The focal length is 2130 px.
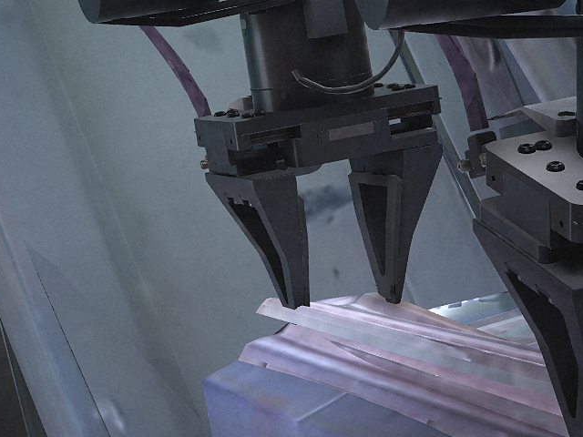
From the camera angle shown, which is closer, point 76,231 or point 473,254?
point 76,231

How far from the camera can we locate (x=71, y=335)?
1.285 m

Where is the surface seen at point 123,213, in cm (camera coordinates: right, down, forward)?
(-10.5, -0.3, 133.8)

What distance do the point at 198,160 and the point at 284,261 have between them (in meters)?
0.416

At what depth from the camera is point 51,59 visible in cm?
134.2

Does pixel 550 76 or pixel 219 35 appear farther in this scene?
pixel 550 76

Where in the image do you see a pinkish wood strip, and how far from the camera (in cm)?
[442, 344], 84.3 cm

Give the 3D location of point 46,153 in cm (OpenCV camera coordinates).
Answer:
(-15.2, -4.0, 131.9)

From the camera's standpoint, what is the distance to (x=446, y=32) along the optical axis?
66.7 centimetres

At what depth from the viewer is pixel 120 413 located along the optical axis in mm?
1285

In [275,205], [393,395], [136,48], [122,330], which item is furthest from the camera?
[136,48]

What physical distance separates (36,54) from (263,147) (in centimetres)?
36.9

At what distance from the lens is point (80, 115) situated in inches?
53.04

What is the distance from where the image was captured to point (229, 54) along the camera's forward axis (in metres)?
1.432

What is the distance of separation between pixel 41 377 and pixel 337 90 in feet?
1.324

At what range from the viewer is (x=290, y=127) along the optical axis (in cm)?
96.2

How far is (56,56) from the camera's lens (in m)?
1.353

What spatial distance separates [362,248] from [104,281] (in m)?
0.206
